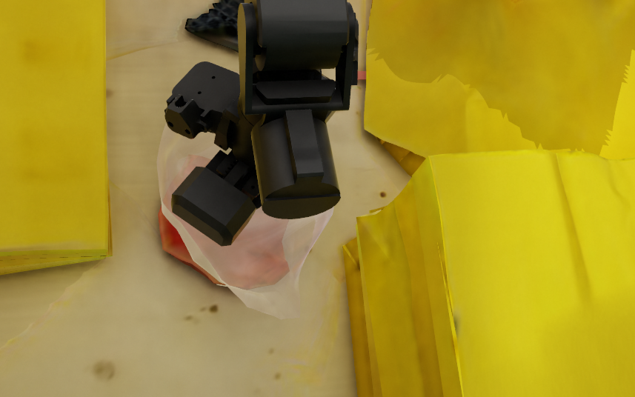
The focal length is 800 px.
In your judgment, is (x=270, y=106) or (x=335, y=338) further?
(x=335, y=338)

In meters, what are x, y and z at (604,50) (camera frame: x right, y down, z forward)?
(0.296, -0.152, 0.828)

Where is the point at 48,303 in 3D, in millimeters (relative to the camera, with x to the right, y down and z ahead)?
(-243, 95, 721)

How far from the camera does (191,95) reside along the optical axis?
0.668 m

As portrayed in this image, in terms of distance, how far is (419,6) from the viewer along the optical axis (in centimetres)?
82.4

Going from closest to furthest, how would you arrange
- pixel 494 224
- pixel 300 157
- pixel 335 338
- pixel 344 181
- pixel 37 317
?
pixel 300 157
pixel 494 224
pixel 37 317
pixel 335 338
pixel 344 181

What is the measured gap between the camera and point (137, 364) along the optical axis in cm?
72.3

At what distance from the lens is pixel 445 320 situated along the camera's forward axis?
0.594 m

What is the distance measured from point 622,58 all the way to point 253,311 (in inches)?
18.44

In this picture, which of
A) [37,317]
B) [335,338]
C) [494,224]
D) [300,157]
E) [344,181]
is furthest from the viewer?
[344,181]

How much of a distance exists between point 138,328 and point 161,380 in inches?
2.04

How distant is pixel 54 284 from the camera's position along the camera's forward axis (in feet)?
2.386

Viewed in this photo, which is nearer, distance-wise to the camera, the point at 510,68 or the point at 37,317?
the point at 37,317

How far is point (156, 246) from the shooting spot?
75.8 centimetres

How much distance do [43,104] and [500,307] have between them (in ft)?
1.352

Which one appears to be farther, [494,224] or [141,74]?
[141,74]

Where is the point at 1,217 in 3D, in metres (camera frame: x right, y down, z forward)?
(-0.254, 0.015, 0.642)

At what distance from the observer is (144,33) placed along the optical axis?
32.23 inches

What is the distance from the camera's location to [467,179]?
0.623m

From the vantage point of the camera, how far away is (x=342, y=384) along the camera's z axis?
75.8 cm

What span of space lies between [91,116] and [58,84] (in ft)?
0.131

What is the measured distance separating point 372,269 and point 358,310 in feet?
0.323

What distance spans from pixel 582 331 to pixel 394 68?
0.349 meters
